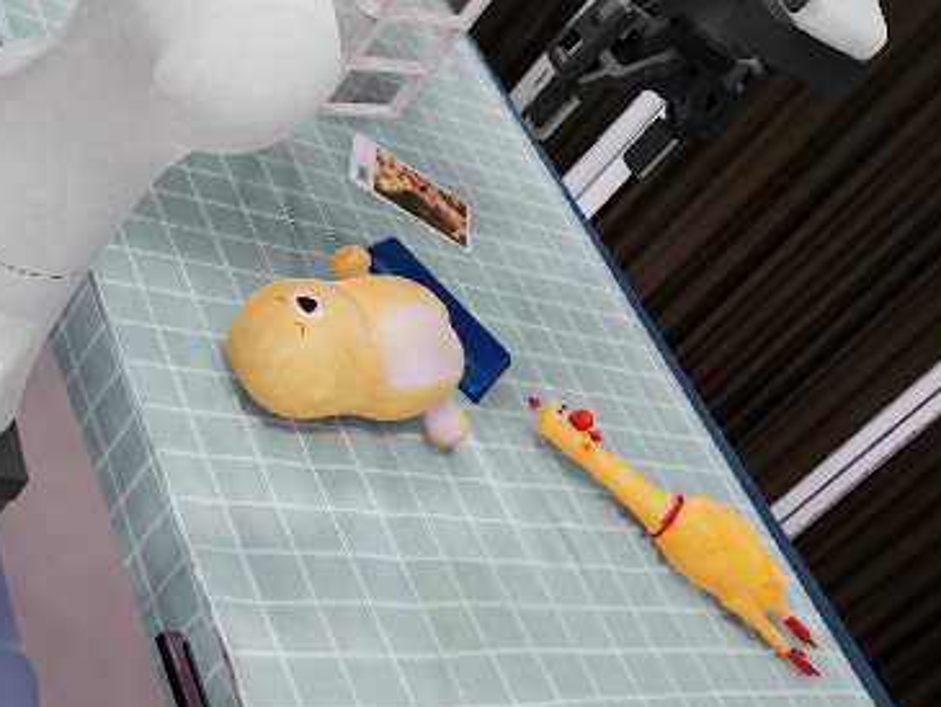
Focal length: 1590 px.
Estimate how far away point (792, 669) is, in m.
1.332
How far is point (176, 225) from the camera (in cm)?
126.5
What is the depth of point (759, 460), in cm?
177.9
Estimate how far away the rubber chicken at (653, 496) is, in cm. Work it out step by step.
Actual size ≈ 25.8 cm
Endpoints: (544, 407), (783, 603)
Size in the image = √((783 − 544)² + (603 − 407)²) = 309 px
Depth = focal length × actual size / size in the image = 1590 × 25.8 / 309 = 132.8 cm
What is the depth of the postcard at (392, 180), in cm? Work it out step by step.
Actual size ≈ 13.9 cm
Endpoints: (350, 154), (468, 228)
Size in the image = √((468 − 350)² + (228 − 154)²) = 139 px
Depth = focal length × actual size / size in the image = 1590 × 13.9 / 139 = 159.0 cm
